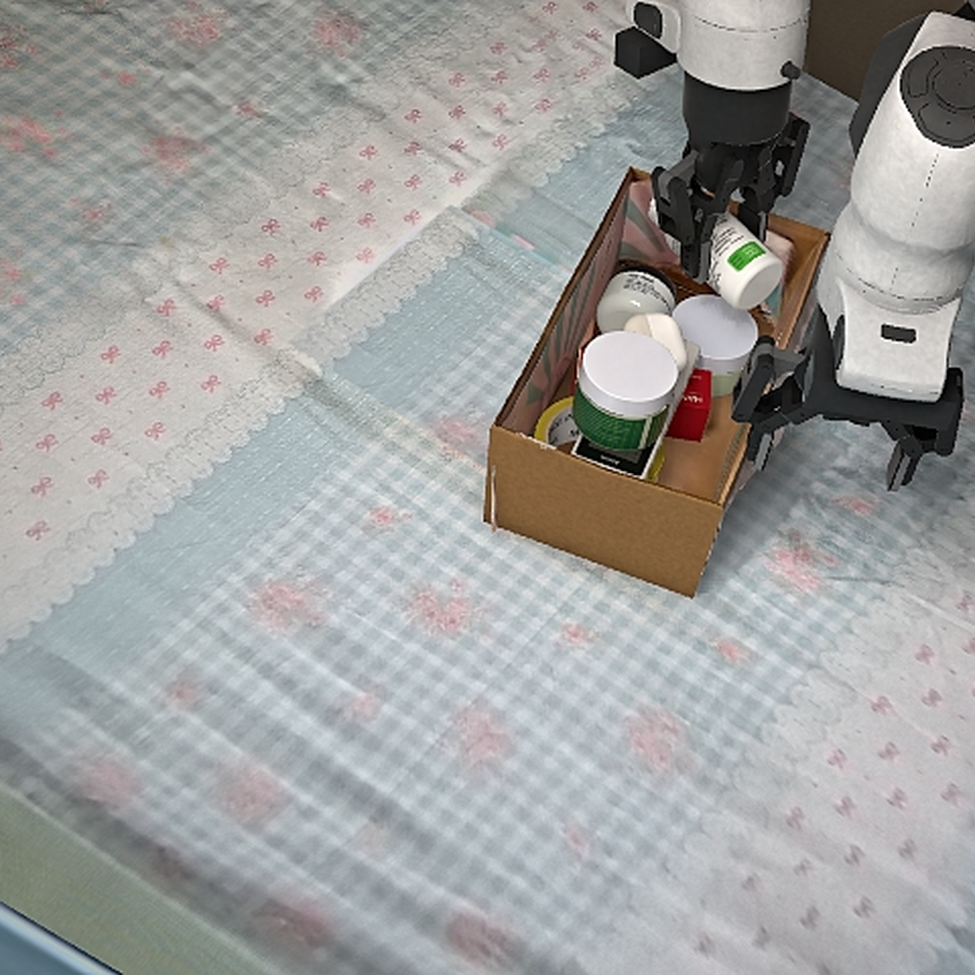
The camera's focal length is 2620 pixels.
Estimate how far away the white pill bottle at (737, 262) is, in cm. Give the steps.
Physical size ~ 4.7 cm
Opposite edges: (714, 288), (759, 239)
Size in the image = sqrt((759 - 714)**2 + (288 - 239)**2) = 67 px
Distance = focal length * physical size / size in the image = 2620 * 4.7 / 67 = 183.8 cm
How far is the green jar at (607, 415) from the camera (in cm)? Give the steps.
Physical size ~ 6.5 cm
Opposite edges: (571, 408), (662, 428)
Size in the image = sqrt((662 - 571)**2 + (428 - 408)**2) = 93 px
Distance = focal length * physical size / size in the image = 2620 * 6.5 / 93 = 183.1 cm
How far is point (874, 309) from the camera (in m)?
1.58
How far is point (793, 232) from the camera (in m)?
1.97
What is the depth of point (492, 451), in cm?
179.2
